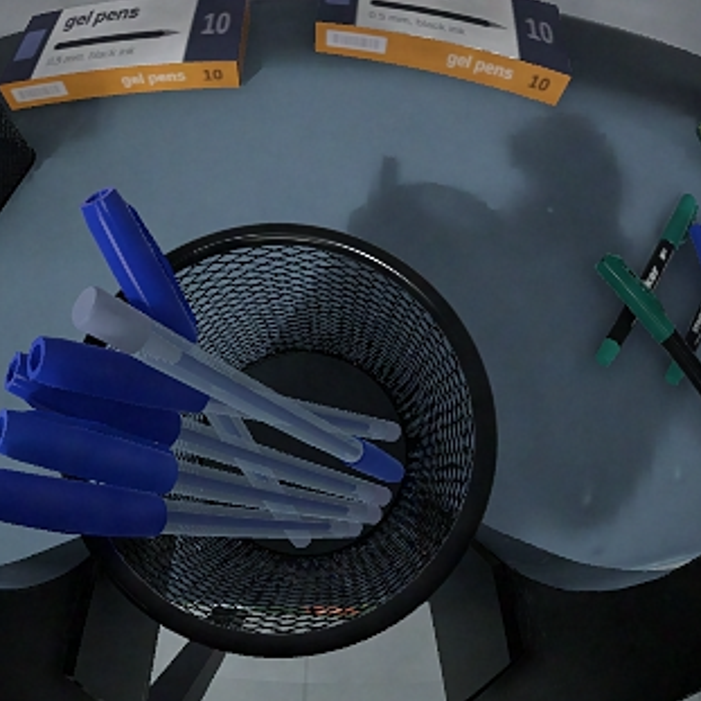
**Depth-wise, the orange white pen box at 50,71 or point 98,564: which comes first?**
point 98,564

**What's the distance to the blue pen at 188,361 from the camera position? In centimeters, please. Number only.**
8.5

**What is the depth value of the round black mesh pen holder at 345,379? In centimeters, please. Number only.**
19.3

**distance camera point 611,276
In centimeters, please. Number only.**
21.4

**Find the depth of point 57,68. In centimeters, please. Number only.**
22.7

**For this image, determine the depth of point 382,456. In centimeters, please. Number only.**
15.9

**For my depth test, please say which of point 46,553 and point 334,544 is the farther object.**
point 334,544

